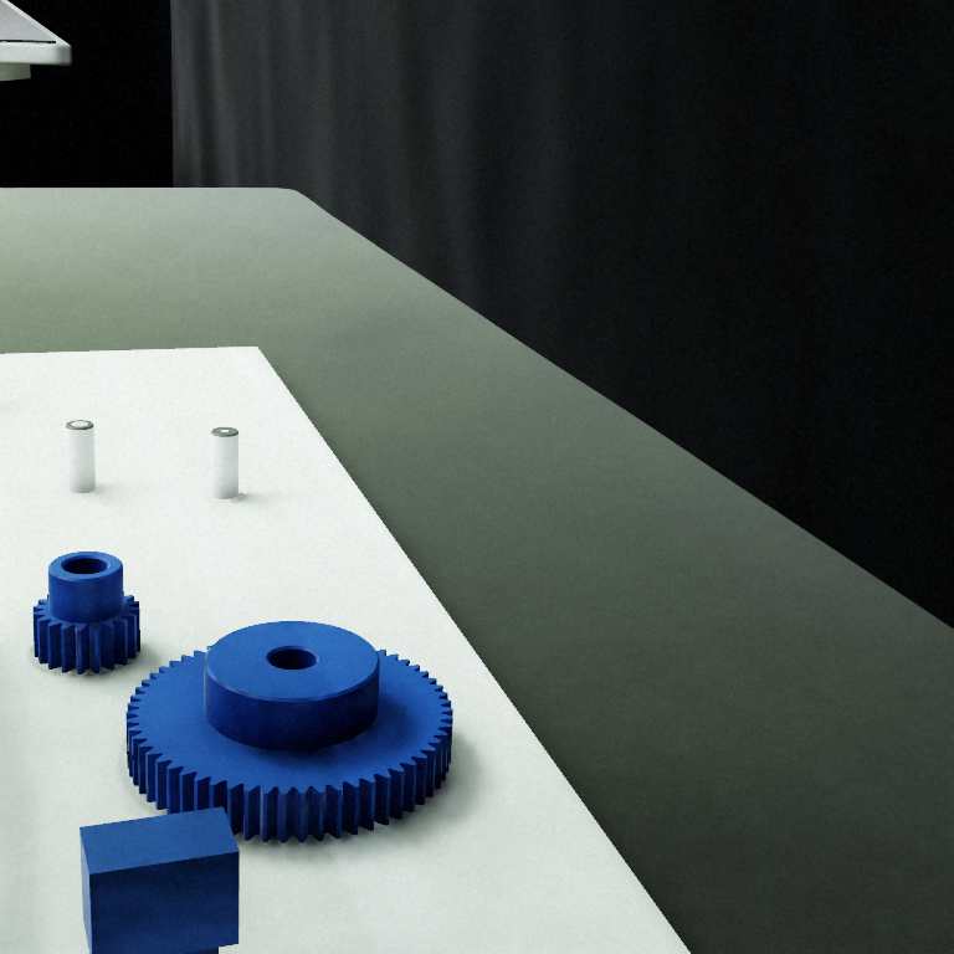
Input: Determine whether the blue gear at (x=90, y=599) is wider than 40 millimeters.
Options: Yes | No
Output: No
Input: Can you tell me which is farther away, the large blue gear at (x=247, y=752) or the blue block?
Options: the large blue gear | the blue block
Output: the large blue gear
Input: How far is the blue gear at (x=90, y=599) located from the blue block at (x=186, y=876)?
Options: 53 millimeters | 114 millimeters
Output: 114 millimeters
